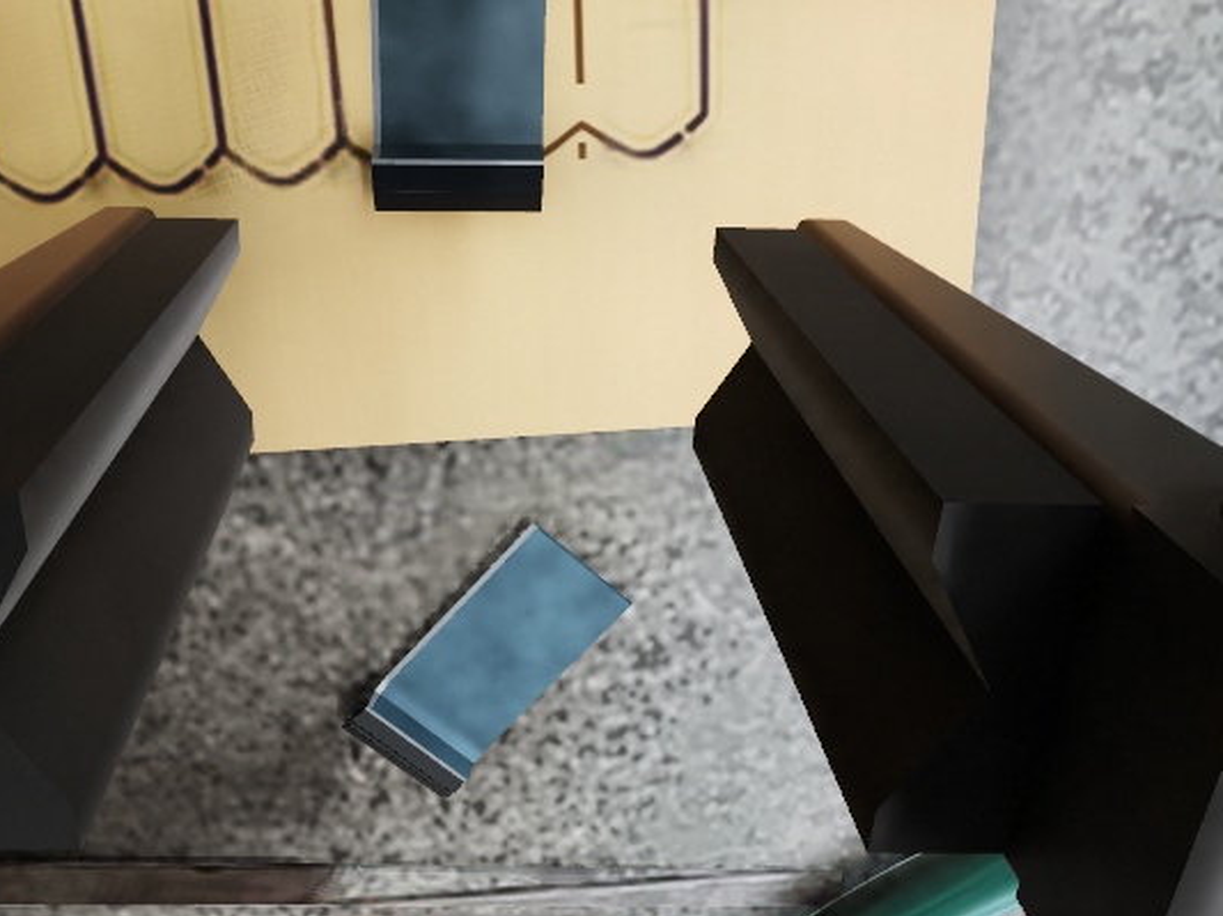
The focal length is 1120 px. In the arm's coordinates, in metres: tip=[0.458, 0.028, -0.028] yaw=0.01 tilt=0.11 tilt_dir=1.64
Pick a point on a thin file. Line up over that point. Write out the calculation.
Thin file: at (347, 878)
Where the gripper would land: (476, 240)
Offset right in the image ~ -0.023 m
Offset up in the image ~ -0.127 m
Image right, in the arm's axes = (cos(yaw), sin(yaw)) = (cos(0.01), sin(0.01)) = (1.000, 0.010)
Image up, in the arm's axes = (-sin(yaw), cos(yaw)) = (-0.010, 1.000)
Move = offset right * image right + offset up * image up = -0.023 * (1.000, 0.010) + (-0.127) * (-0.010, 1.000) = (-0.022, -0.127) m
New position = tip + move = (0.458, 0.028) + (-0.022, -0.127) = (0.436, -0.099) m
Length of the move = sqrt((-0.022)**2 + (-0.127)**2) = 0.129 m
Lined up already (within 0.02 m)? 0.129 >= 0.02, so no
